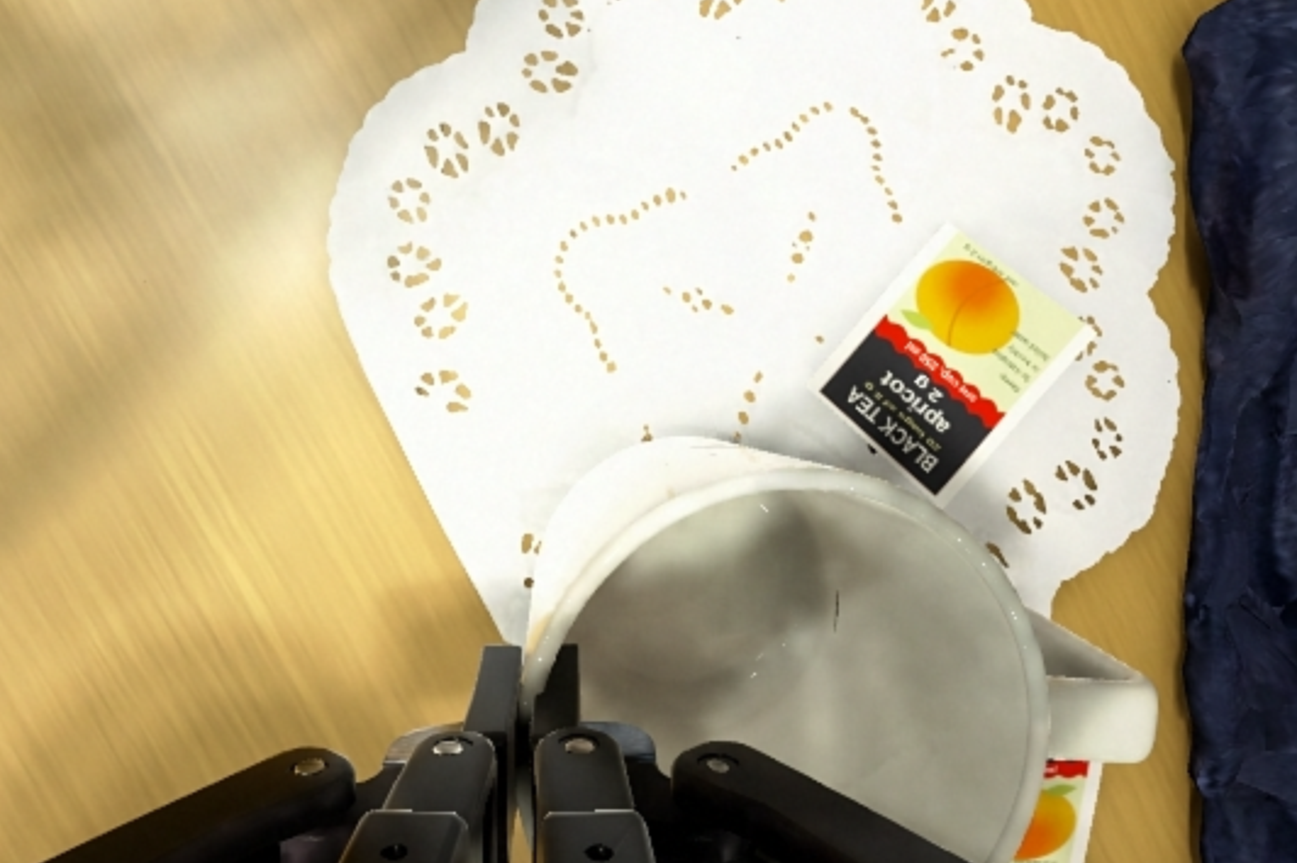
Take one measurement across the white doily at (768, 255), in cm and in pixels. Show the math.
Actual size: about 24.0 cm
Opposite edges: (334, 294), (1174, 220)
Size in the image = sqrt((1174 - 334)^2 + (294 - 220)^2) = 843 px
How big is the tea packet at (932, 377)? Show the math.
Actual size: about 6.4 cm
Opposite edges: (872, 446), (1021, 277)
Size in the image = sqrt((1021 - 872)^2 + (446 - 277)^2) = 225 px
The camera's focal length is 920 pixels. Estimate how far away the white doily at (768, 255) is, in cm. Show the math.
Depth = focal length * actual size / size in the image = 920 * 24.0 / 843 = 26.2 cm
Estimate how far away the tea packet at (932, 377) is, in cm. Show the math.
Depth = focal length * actual size / size in the image = 920 * 6.4 / 225 = 26.2 cm
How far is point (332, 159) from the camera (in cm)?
24.3
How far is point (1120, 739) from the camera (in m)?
0.174
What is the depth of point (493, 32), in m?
0.245
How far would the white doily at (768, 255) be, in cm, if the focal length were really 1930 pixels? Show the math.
Depth = focal length * actual size / size in the image = 1930 * 24.0 / 843 = 54.9 cm
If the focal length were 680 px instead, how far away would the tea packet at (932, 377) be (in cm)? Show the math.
Depth = focal length * actual size / size in the image = 680 * 6.4 / 225 = 19.3 cm
